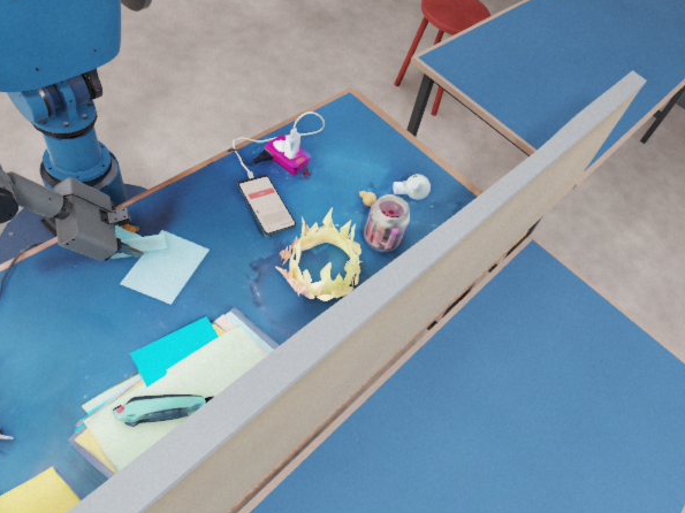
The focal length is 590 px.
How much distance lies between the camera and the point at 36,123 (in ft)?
4.327

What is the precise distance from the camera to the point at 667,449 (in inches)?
45.98

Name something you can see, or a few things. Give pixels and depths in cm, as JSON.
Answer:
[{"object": "yellow paper crown", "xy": [309, 237], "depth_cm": 130.1}, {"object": "phone", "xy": [258, 201], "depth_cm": 138.3}, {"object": "magenta block", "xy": [304, 159], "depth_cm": 144.1}]

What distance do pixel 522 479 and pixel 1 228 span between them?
185.7 centimetres

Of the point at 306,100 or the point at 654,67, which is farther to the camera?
the point at 306,100

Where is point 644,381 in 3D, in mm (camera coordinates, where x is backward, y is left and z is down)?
(-1256, -688, 286)

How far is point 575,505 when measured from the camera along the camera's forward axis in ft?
3.538

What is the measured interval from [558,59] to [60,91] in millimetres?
1485

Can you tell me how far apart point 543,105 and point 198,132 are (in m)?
1.403

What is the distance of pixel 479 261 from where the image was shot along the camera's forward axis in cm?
122.5

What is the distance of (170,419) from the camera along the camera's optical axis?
1.071 meters

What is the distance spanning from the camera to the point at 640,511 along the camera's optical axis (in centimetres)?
108.5

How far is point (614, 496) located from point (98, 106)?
7.575 ft

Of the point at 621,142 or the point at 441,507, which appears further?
the point at 621,142

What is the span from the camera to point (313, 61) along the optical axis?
9.484 ft

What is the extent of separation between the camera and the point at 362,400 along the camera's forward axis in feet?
3.774

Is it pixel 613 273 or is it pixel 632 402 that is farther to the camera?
pixel 613 273

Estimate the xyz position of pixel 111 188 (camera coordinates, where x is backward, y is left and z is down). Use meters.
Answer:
(-1.496, 0.532, -0.160)
